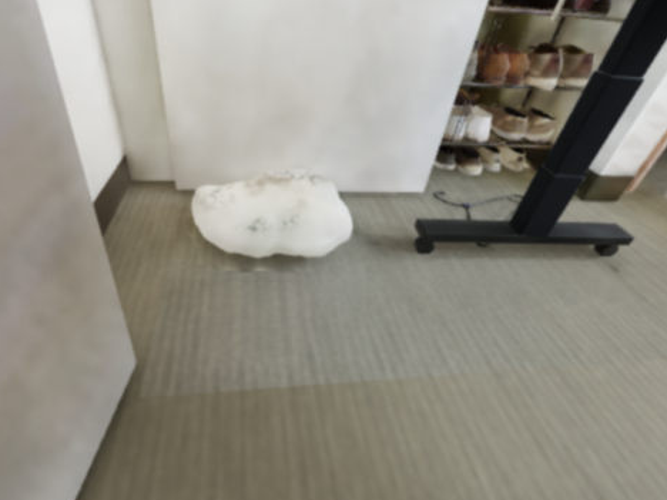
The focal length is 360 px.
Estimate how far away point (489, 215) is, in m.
1.127
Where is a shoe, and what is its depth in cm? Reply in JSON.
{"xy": [545, 67], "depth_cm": 111.8}
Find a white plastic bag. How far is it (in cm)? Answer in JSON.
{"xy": [311, 230], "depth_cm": 85.1}
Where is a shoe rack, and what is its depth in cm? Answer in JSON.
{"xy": [525, 10], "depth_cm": 103.1}
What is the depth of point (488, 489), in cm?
52.6
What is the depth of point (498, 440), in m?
0.582
